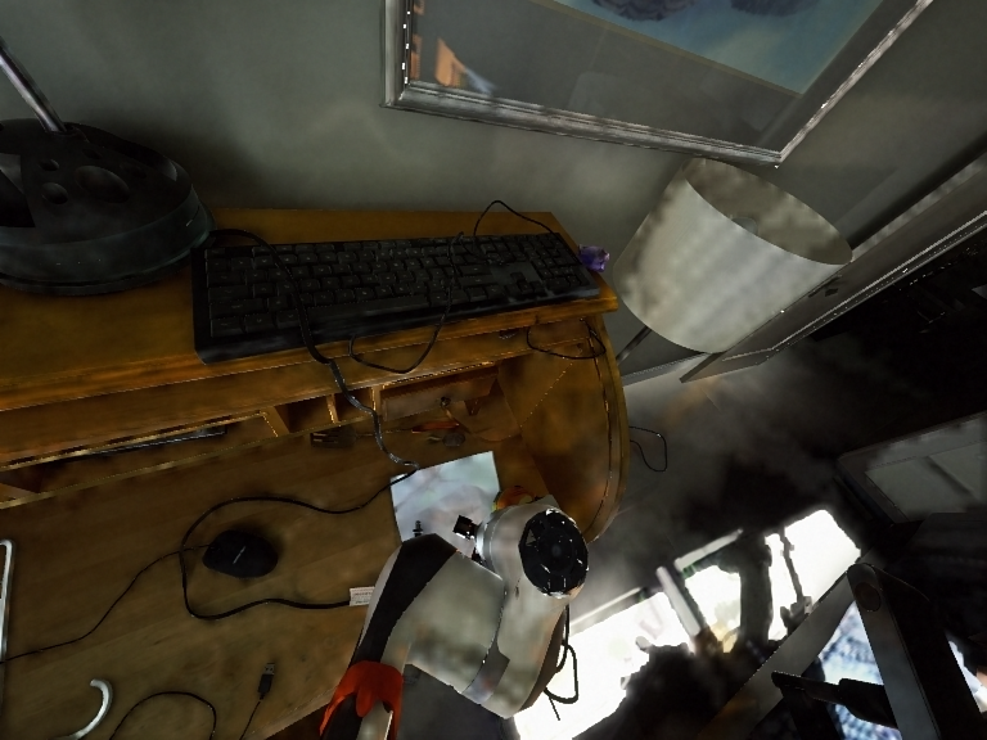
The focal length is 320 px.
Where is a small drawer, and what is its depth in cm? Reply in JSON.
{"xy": [413, 392], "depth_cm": 51.8}
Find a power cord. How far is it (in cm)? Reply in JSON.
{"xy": [357, 598], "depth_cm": 52.3}
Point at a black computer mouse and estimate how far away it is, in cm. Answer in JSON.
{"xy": [251, 555], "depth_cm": 51.2}
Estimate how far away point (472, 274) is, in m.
0.39
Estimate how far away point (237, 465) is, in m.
0.60
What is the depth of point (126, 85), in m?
0.31
